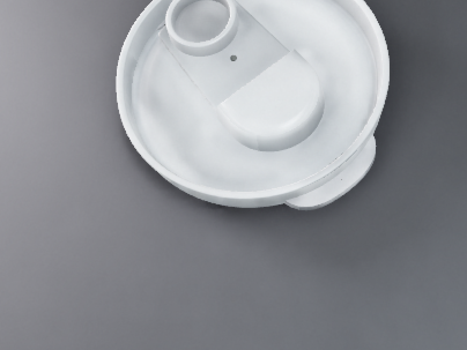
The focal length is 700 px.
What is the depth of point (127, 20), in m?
0.264
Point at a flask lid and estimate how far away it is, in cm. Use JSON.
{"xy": [241, 42], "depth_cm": 23.1}
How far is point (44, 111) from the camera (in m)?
0.253
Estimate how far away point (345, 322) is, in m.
0.199
